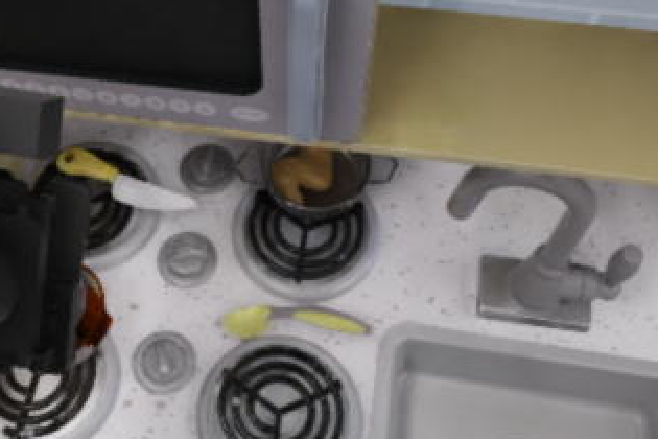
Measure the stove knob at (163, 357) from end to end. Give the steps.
True size ~ 3.4 cm
Edge pixels: (163, 341), (163, 384)
Size in the image = 384 - 341 = 43 px
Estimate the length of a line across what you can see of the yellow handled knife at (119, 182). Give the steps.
True size ~ 12.0 cm
Edge pixels: (60, 156), (176, 208)
Size in the image = sqrt((176 - 60)**2 + (208 - 156)**2) = 127 px
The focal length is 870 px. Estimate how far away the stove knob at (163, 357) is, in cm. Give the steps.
Distance = focal length * true size / size in the image = 870 * 3.4 / 43 = 68.8 cm
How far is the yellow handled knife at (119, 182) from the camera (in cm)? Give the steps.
Distance = focal length * true size / size in the image = 870 * 12.0 / 127 = 82.2 cm
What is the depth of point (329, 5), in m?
0.450
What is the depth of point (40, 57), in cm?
54.7
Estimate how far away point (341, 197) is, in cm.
78.5
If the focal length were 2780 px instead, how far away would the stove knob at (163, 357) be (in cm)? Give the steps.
Distance = focal length * true size / size in the image = 2780 * 3.4 / 43 = 219.8 cm
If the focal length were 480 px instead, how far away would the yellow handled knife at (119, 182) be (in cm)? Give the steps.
Distance = focal length * true size / size in the image = 480 * 12.0 / 127 = 45.4 cm
